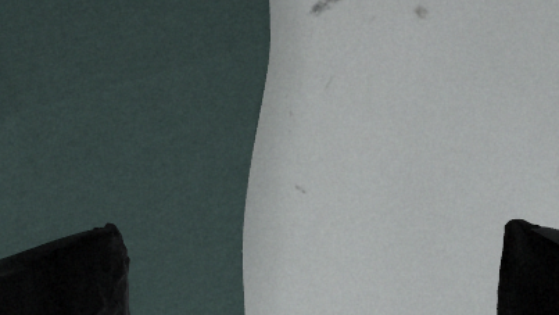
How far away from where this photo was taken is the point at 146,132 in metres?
0.23

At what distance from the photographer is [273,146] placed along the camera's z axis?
310 millimetres

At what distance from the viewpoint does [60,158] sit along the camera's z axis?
22.1cm

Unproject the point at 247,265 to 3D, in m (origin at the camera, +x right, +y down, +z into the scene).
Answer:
(-0.014, 0.049, 0.307)

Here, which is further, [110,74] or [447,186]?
[447,186]

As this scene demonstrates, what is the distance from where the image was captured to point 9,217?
21.8cm

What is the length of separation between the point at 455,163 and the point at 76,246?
1.002ft

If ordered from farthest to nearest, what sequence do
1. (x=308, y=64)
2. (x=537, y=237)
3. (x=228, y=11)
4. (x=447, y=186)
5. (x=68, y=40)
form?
(x=447, y=186), (x=308, y=64), (x=228, y=11), (x=68, y=40), (x=537, y=237)

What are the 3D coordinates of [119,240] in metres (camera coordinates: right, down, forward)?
(-0.025, 0.013, 0.107)

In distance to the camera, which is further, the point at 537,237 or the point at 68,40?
the point at 68,40

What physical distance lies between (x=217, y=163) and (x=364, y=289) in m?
0.13

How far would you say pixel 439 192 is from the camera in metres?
0.36

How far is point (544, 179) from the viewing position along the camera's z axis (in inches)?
16.06

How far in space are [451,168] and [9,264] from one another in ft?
1.04

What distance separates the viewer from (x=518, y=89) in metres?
0.39

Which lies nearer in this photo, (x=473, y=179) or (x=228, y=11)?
(x=228, y=11)

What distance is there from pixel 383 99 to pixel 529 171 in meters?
0.12

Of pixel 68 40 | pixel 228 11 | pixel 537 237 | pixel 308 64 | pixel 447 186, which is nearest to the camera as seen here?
pixel 537 237

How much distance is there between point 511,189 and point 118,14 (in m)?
0.26

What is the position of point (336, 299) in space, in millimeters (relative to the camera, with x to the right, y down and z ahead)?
(28, 69, 334)

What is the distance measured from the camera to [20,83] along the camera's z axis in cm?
21.3

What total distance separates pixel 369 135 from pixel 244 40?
0.372 feet

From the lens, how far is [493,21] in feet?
1.24
